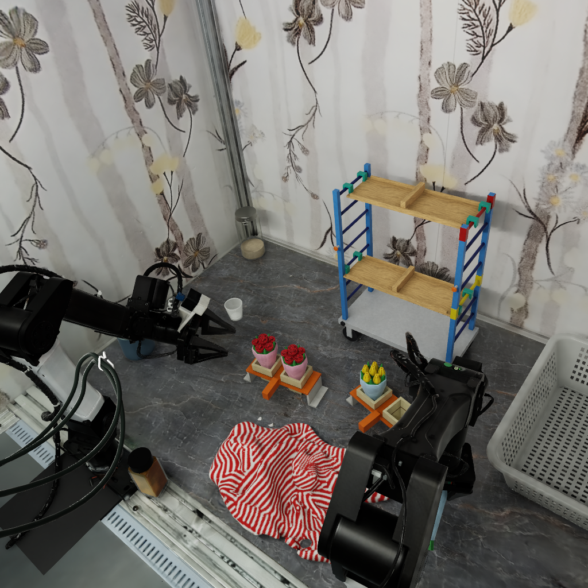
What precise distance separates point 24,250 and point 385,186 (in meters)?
0.760

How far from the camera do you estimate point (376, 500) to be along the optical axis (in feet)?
3.080

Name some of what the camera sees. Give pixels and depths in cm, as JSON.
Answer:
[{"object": "trolley", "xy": [455, 338], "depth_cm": 106.5}, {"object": "shelf", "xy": [426, 286], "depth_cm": 107.4}, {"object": "roses", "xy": [267, 351], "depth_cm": 110.5}, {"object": "small jar", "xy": [153, 488], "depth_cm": 96.8}, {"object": "plastic basket", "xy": [561, 349], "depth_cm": 105.4}]

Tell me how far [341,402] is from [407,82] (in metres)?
0.672

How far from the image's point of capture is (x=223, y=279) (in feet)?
4.841

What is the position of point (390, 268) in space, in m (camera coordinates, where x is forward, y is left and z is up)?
(1.129, -0.203, 0.054)

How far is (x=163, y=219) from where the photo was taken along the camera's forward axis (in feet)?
4.592

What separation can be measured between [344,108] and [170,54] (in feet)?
1.393

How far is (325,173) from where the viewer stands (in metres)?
1.365

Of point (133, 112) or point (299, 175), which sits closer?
point (133, 112)

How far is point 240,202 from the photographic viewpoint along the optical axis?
5.218 ft

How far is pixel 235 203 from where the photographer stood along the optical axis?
5.211ft

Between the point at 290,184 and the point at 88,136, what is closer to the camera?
the point at 88,136

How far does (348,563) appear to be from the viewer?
0.491 m

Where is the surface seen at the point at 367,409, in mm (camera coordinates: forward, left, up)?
(1050, -145, -226)

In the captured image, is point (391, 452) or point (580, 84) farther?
point (580, 84)

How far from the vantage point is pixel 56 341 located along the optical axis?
0.841m

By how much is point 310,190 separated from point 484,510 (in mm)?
877
